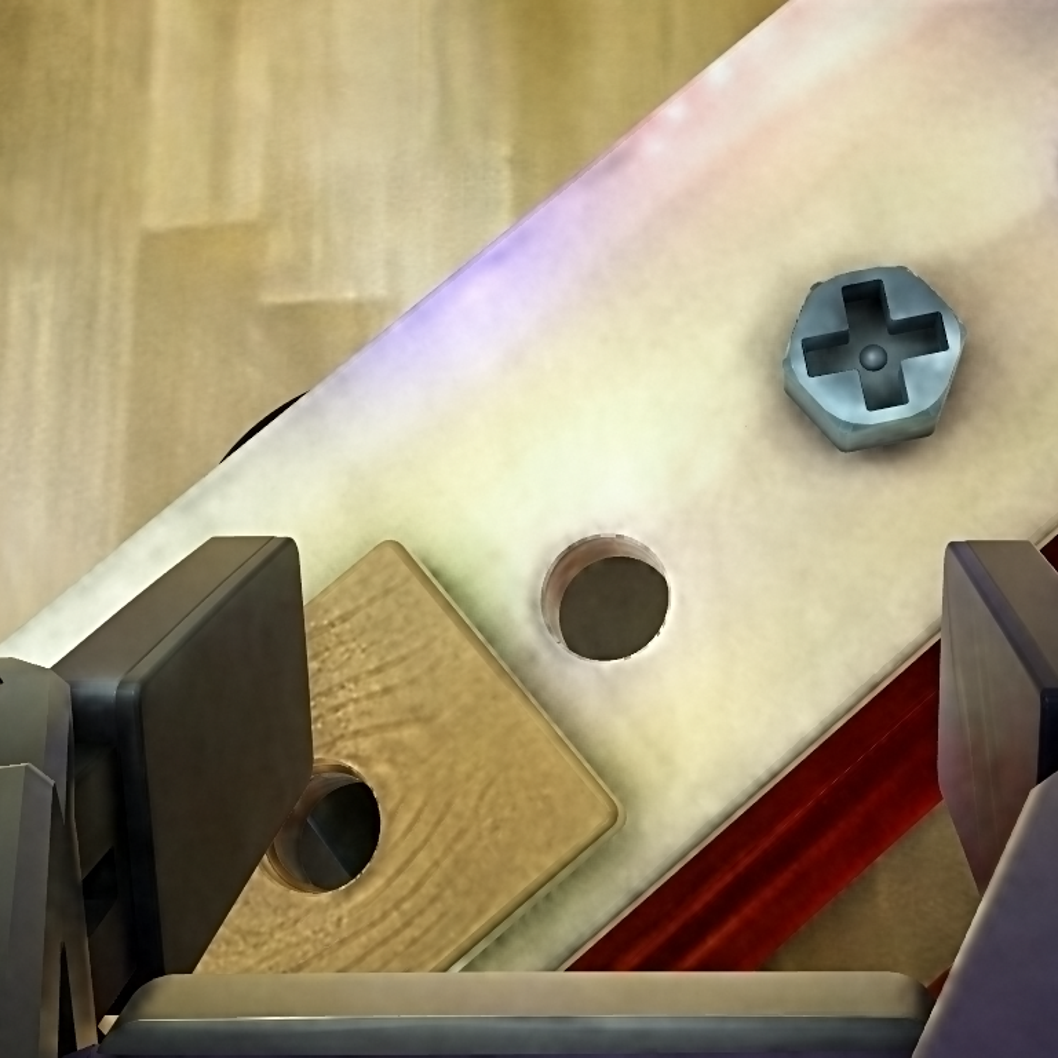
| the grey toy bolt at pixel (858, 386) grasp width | 2 cm |
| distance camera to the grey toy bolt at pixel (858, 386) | 16 cm |
